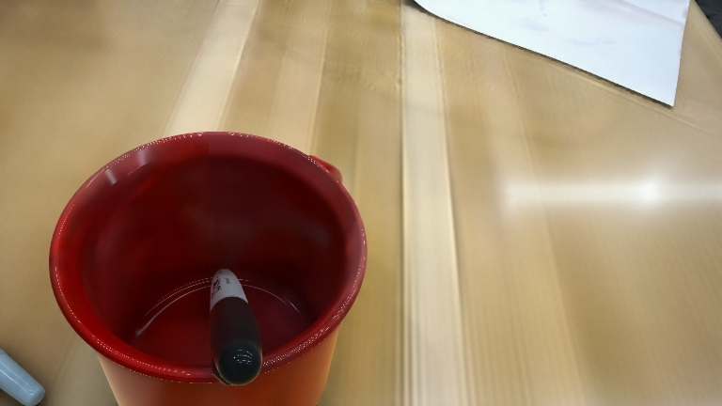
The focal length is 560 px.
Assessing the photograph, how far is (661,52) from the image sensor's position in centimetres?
44.5

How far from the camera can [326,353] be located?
177 mm

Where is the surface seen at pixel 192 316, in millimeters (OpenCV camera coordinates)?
(-69, 46, 229)

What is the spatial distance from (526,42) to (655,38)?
12.3 cm

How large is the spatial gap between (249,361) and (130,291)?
0.117m

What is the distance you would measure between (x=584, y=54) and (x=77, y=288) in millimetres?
391

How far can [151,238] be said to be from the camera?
20.4 cm

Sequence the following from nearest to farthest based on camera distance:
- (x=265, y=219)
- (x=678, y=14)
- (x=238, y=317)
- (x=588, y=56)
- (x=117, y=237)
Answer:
(x=238, y=317)
(x=117, y=237)
(x=265, y=219)
(x=588, y=56)
(x=678, y=14)

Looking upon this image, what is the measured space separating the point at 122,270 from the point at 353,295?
9.1 centimetres

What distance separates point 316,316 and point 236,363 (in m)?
0.122

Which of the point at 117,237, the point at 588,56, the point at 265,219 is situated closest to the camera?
the point at 117,237

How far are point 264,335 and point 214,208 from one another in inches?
2.25

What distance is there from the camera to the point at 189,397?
0.150 meters

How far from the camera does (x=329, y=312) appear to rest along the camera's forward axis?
6.07 inches

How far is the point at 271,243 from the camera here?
0.225m

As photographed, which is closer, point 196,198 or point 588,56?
point 196,198

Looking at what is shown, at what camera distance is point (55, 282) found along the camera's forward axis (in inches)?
5.69

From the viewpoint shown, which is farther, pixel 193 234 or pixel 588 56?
pixel 588 56

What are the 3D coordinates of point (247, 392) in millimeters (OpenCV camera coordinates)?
(-31, 52, 153)

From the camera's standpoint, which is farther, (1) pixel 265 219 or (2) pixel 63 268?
(1) pixel 265 219

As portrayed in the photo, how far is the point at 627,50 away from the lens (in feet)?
1.440

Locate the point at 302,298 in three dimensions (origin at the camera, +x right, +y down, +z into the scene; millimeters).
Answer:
(-25, 40, 237)

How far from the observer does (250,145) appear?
19.2cm
